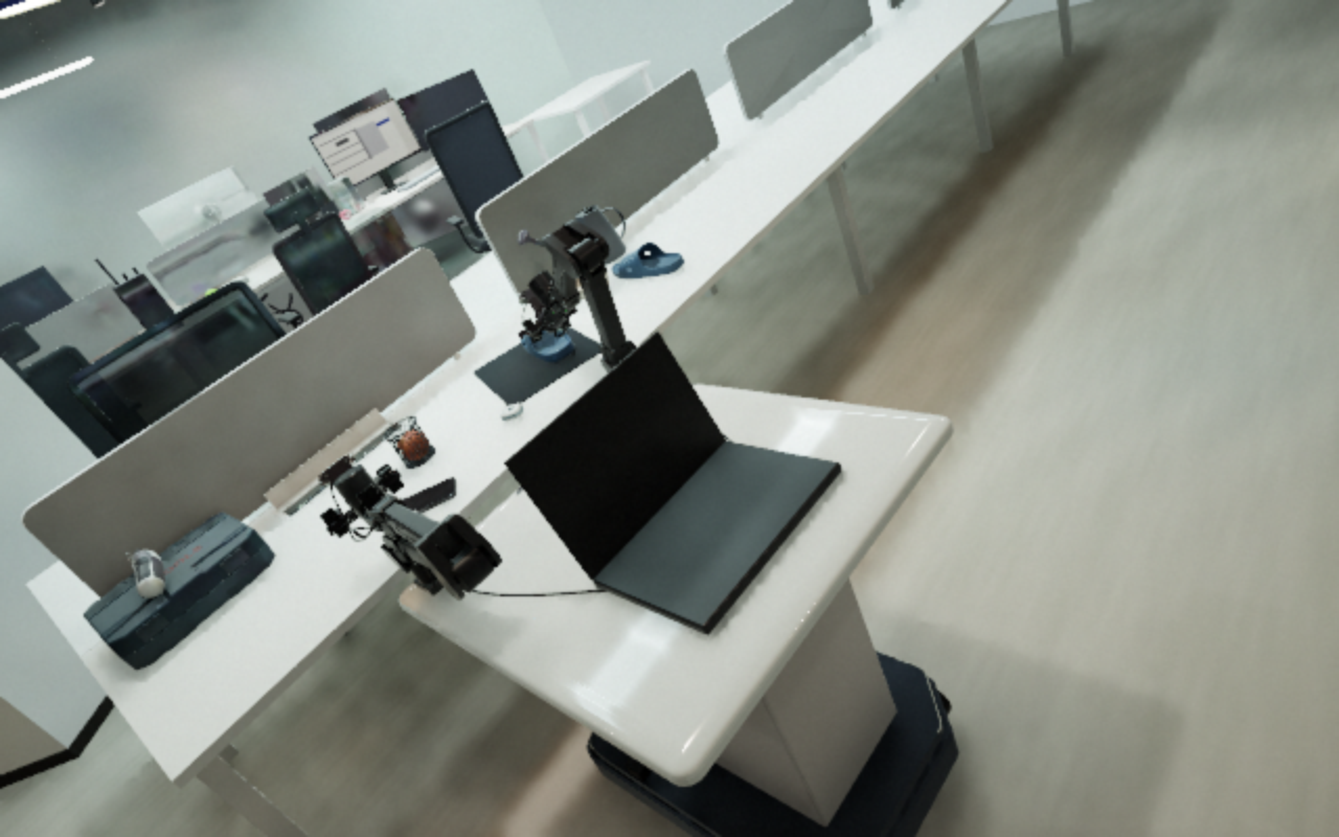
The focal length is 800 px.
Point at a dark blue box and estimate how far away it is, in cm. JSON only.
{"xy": [145, 628], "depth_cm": 166.7}
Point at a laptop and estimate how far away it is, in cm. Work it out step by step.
Position in the image: (586, 471)
Endpoints: (570, 406), (766, 564)
Span in pixels = √((766 − 570)² + (564 − 406)²) = 252 px
Real span ≈ 40.9 cm
Distance from the camera = focal length × real span ÷ span in pixels = 800 × 40.9 ÷ 252 = 129.8 cm
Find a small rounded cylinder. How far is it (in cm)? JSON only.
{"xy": [155, 574], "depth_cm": 171.2}
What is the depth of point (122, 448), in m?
1.841
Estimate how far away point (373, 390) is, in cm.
227.2
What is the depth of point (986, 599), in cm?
193.1
